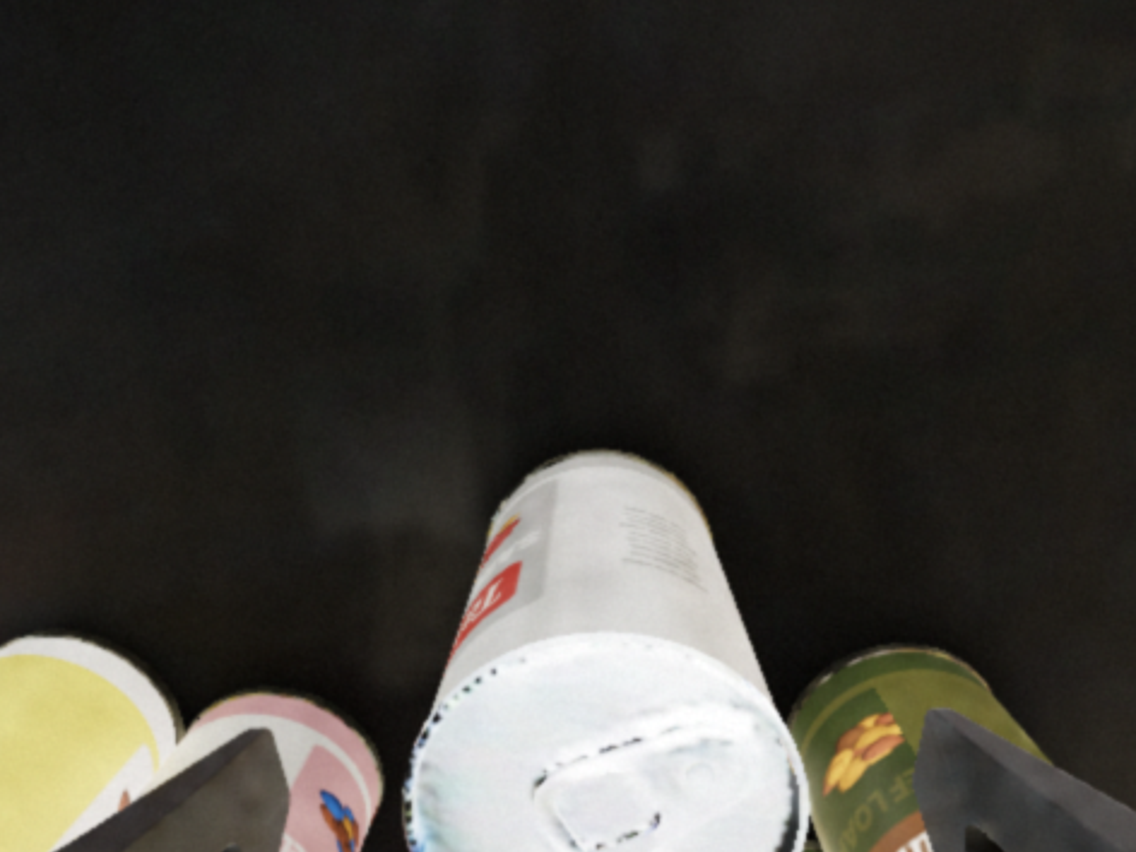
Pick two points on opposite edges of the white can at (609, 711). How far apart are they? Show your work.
Actual size: about 5.1 cm
Endpoints: (402, 793), (755, 654)
Size in pixels = sqrt((755 - 402)^2 + (793 - 654)^2) = 379 px
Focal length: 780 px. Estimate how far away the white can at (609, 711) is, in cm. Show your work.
Distance = focal length * actual size / size in pixels = 780 * 5.1 / 379 = 10.5 cm
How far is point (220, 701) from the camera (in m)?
0.197
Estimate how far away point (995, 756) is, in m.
0.087
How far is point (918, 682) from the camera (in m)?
0.176
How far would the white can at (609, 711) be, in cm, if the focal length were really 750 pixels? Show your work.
Distance = focal length * actual size / size in pixels = 750 * 5.1 / 379 = 10.1 cm
